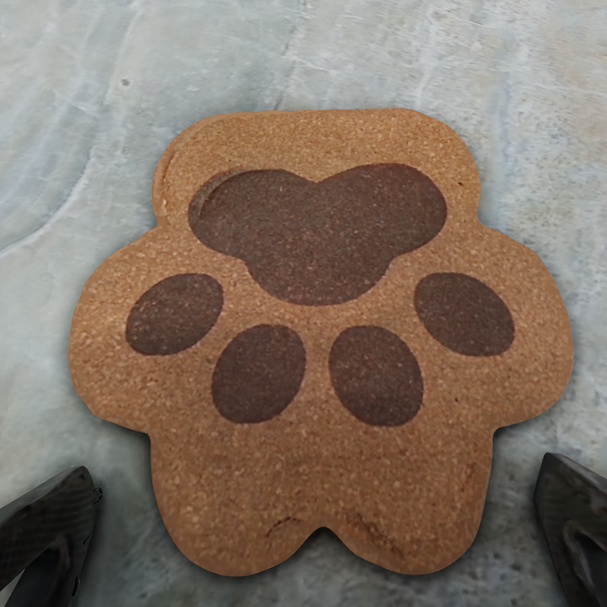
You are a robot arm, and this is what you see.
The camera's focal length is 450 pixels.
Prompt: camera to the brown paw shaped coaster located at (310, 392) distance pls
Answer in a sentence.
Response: The brown paw shaped coaster located at (310, 392) sits 10.1 cm from the camera.

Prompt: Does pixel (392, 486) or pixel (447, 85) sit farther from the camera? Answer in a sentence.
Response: Of pixel (392, 486) and pixel (447, 85), the one with the larger depth is pixel (447, 85).

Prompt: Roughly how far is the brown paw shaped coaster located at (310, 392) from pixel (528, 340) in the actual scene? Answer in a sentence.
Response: Taking depth into account, the brown paw shaped coaster located at (310, 392) and pixel (528, 340) are 5.2 cm apart.

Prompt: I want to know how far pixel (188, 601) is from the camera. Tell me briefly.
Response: Measured from the camera, pixel (188, 601) is 9.2 cm away.

